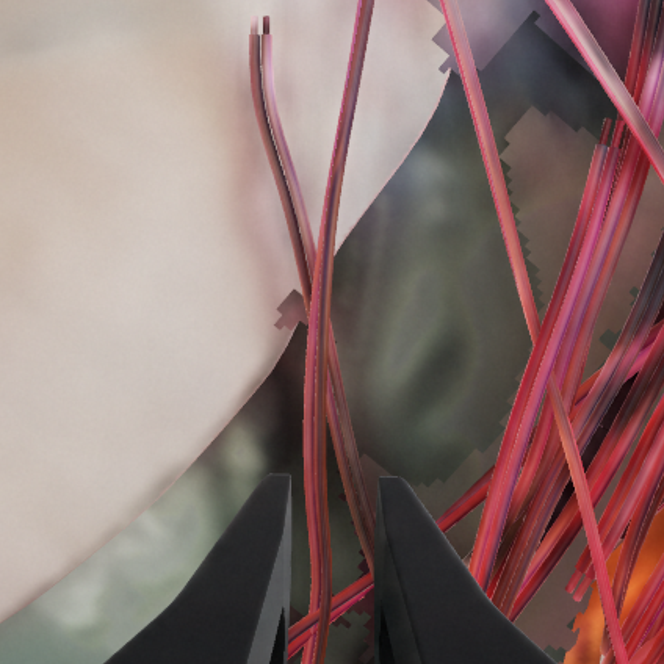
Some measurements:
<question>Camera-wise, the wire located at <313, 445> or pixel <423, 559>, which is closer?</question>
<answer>pixel <423, 559></answer>
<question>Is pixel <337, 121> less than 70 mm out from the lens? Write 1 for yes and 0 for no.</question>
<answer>0</answer>
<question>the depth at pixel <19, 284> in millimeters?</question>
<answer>134 mm</answer>
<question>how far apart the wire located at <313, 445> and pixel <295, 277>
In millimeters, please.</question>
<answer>23 mm</answer>
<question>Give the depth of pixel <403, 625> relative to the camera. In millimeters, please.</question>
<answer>84 mm</answer>
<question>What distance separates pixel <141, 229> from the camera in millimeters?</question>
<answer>133 mm</answer>
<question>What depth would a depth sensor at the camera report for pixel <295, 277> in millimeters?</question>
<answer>134 mm</answer>
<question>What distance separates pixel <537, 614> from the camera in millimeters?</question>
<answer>142 mm</answer>
